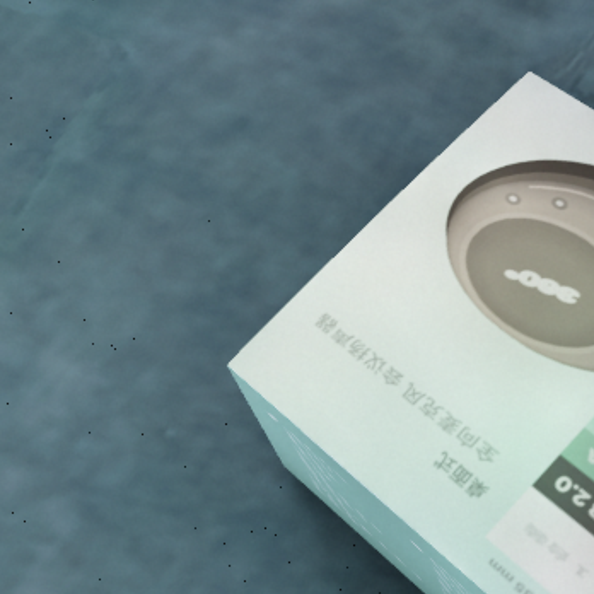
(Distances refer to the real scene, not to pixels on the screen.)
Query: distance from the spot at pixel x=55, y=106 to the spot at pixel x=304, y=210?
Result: 151mm
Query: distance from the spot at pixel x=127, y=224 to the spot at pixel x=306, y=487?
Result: 161mm
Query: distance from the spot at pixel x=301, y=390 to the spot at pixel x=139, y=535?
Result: 131mm
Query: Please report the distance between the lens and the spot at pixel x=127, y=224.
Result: 647mm
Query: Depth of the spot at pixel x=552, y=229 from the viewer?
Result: 487mm
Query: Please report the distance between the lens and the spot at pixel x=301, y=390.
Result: 479mm
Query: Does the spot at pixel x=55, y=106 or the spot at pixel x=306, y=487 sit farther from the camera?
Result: the spot at pixel x=55, y=106
